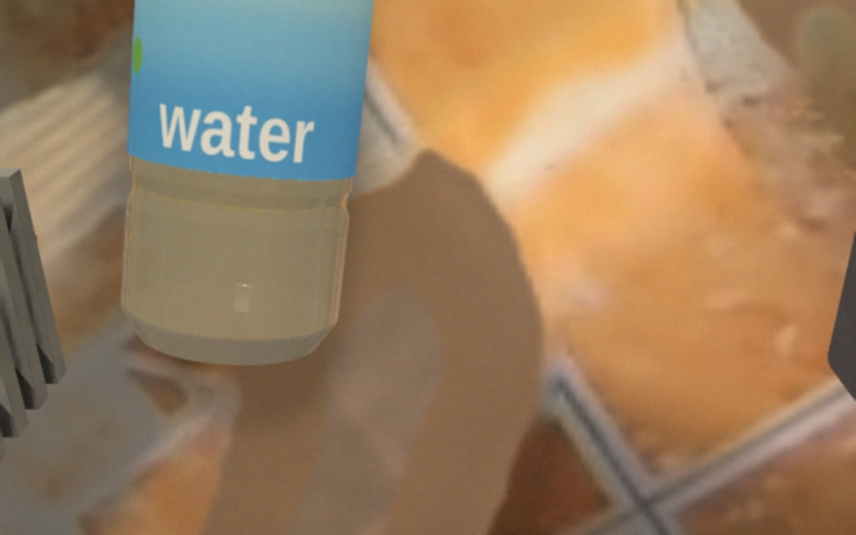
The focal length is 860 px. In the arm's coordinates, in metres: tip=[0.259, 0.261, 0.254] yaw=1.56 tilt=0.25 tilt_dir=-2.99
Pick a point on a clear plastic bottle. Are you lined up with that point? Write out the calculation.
Clear plastic bottle: pixel (210, 218)
Where the gripper would land: (472, 144)
Gap right in the picture ≈ -0.060 m
Gap up in the picture ≈ -0.014 m
Picture right, in the arm's axes = (cos(yaw), sin(yaw)) = (cos(1.56), sin(1.56)) = (0.011, 1.000)
Picture up, in the arm's axes = (-sin(yaw), cos(yaw)) = (-1.000, 0.011)
Move = gap right * picture right + gap up * picture up = -0.060 * (0.011, 1.000) + (-0.014) * (-1.000, 0.011) = (0.013, -0.060) m
Target = tip + move = (0.259, 0.261) + (0.013, -0.060) = (0.272, 0.201) m
Length of the move = sqrt(0.013^2 + (-0.060)^2) = 0.061 m
Lined up (within 0.02 m)? 0.061 >= 0.02, so no
